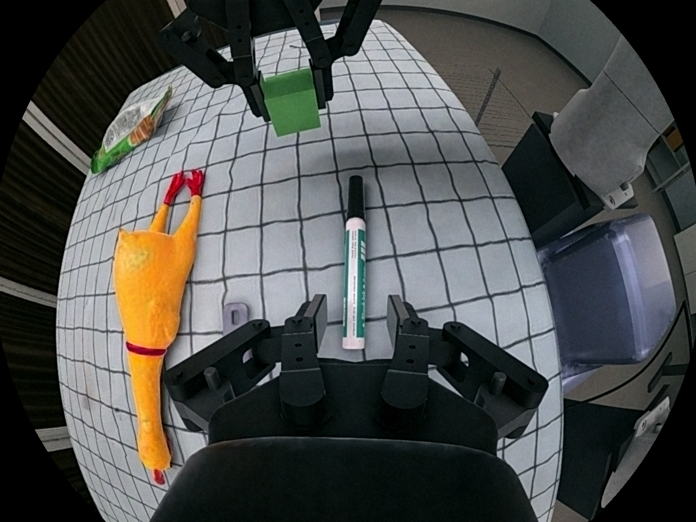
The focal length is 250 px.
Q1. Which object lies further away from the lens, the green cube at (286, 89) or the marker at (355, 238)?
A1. The marker.

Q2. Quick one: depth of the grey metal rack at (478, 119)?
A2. 74.4 cm.

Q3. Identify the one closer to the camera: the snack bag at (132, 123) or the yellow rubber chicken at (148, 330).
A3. The yellow rubber chicken.

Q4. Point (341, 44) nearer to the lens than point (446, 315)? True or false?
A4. True.

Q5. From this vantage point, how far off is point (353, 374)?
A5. 7.6 cm.

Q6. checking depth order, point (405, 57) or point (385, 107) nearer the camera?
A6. Point (385, 107).

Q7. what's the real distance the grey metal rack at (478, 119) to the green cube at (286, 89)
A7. 92.2 cm.

